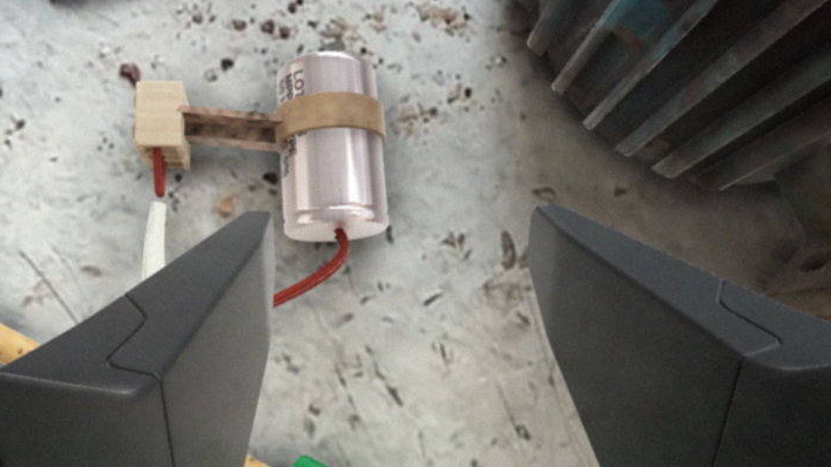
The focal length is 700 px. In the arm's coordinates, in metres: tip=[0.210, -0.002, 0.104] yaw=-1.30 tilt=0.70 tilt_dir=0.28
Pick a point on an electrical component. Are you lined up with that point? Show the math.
Electrical component: pixel (333, 87)
Spot straight below the gripper: (376, 300)
Gap right in the picture ≈ -0.012 m
Gap up in the picture ≈ 0.055 m
Picture right, in the arm's axes = (cos(yaw), sin(yaw)) = (cos(-1.30), sin(-1.30)) = (0.267, -0.964)
Picture up, in the arm's axes = (-sin(yaw), cos(yaw)) = (0.964, 0.267)
Move = gap right × picture right + gap up × picture up = -0.012 × (0.267, -0.964) + 0.055 × (0.964, 0.267) = (0.050, 0.026) m
New position = tip + move = (0.210, -0.002) + (0.050, 0.026) = (0.260, 0.024) m
Length of the move = √(0.050² + 0.026²) = 0.056 m
Lined up (within 0.02 m)? 0.056 ≥ 0.02, so no
